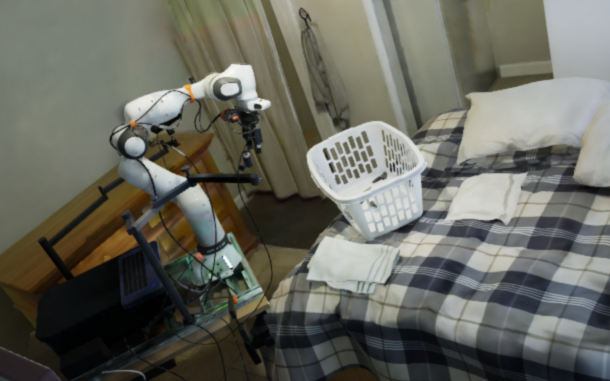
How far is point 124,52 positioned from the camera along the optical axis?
12.103 ft

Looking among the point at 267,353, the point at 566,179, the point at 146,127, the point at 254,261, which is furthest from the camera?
the point at 254,261

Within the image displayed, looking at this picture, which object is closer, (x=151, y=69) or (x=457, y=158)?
(x=457, y=158)

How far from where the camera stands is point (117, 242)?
3085 mm

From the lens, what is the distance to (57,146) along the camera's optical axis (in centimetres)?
337.3

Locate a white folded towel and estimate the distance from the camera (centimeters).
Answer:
(326, 265), 229.4 centimeters

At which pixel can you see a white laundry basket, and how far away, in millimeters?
[384, 208], 2549 millimeters

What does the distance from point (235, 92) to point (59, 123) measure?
162.7 cm

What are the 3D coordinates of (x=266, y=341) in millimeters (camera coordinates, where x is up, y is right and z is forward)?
(-578, -147, 2246)

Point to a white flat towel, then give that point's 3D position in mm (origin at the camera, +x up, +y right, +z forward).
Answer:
(486, 203), at (-52, 722, 2333)

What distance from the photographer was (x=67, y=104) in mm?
3411

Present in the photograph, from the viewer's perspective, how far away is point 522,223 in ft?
7.066

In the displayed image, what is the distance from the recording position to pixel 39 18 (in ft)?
10.727

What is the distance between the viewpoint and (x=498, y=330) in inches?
70.92

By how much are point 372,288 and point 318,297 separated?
249 millimetres

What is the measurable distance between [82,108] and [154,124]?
5.235 feet

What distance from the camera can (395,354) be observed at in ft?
6.803

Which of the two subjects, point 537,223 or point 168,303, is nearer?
point 537,223

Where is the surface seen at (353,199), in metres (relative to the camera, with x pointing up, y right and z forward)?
(-0.034, 0.183, 2.223)

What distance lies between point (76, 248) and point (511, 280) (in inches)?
79.70
